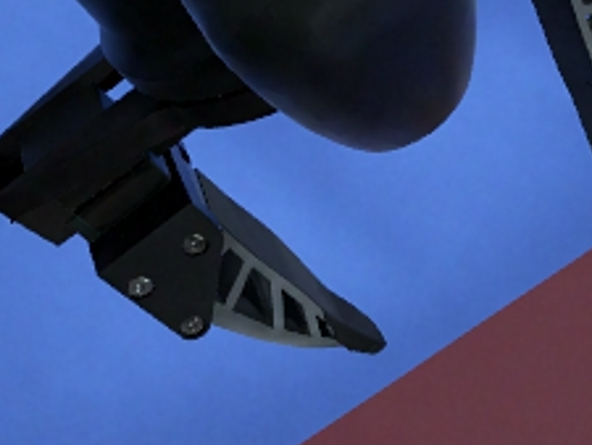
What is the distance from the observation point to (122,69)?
0.533ft

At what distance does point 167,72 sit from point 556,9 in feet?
0.31

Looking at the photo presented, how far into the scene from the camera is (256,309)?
8.46 inches

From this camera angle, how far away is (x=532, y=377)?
0.645ft

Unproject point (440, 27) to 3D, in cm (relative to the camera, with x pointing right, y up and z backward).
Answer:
(1.7, 2.2, -9.7)

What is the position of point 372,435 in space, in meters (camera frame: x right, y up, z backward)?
(0.019, -0.052, -0.204)

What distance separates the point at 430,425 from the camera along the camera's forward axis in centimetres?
20.1

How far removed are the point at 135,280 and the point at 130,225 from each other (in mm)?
12

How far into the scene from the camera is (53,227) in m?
0.18

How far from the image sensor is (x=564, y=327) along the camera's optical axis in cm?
19.7

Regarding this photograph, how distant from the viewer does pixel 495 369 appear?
7.84 inches

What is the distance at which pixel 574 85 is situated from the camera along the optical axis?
21.9 cm

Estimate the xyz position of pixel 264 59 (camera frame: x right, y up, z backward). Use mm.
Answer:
(-3, 17, -91)

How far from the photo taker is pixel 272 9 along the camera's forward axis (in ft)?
0.29
